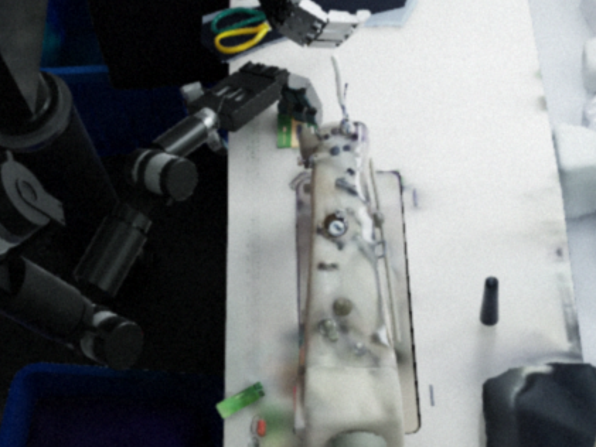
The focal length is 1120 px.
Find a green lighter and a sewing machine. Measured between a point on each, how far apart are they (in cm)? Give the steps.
Green lighter: at (235, 406), depth ≈ 177.4 cm
Sewing machine: at (348, 323), depth ≈ 157.7 cm
Gap across the image ≈ 21.2 cm
Depth gap = 177.4 − 157.7 = 19.7 cm
Straight-line distance = √(gap across the image² + depth gap²) = √(21.2² + 19.7²) = 28.9 cm
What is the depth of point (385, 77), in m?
2.06
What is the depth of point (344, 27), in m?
1.94
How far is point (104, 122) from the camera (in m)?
2.58
